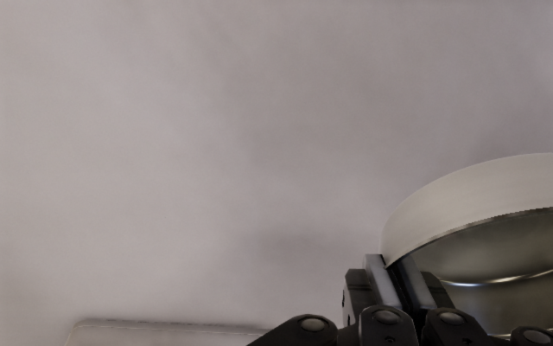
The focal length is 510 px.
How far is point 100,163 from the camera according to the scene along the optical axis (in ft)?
0.856

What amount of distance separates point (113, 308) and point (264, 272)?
109 millimetres

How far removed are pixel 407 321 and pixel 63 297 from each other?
27.7 centimetres

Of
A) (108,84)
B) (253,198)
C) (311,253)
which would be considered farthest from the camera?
(311,253)

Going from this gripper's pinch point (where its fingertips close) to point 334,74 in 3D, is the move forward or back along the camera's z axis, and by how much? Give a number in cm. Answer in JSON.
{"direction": "forward", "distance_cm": 5.5}

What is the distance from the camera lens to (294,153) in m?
0.249

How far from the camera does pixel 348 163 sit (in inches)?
9.86

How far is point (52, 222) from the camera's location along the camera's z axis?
29.0 cm

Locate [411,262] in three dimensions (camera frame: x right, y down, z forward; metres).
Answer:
(0.041, 0.027, 0.154)

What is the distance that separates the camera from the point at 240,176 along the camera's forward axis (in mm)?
260

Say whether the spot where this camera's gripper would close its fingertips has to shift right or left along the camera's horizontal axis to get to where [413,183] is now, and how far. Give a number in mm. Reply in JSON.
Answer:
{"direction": "right", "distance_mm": 34}

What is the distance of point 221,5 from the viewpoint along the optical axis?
20.6 cm

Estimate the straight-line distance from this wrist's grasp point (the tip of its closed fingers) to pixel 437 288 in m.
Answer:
0.023

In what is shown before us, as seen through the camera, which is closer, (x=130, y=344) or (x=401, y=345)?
(x=401, y=345)

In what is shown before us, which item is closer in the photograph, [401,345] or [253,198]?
[401,345]

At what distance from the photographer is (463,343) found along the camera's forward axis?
0.111 meters

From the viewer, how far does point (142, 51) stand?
8.71 inches

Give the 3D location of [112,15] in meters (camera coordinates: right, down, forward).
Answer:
(-0.068, -0.066, 0.212)

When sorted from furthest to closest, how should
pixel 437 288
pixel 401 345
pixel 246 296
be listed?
pixel 246 296, pixel 437 288, pixel 401 345

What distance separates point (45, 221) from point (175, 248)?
0.075 m

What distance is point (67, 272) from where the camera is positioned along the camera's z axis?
0.316 meters

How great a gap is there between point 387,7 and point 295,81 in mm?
50

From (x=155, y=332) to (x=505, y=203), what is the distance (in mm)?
264

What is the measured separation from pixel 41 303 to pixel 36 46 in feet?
0.621

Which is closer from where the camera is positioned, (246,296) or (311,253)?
(311,253)

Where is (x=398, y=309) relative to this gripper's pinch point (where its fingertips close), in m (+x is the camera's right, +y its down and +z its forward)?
(-0.005, -0.003, -0.043)

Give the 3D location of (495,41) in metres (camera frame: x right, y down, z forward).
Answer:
(0.089, -0.053, 0.208)
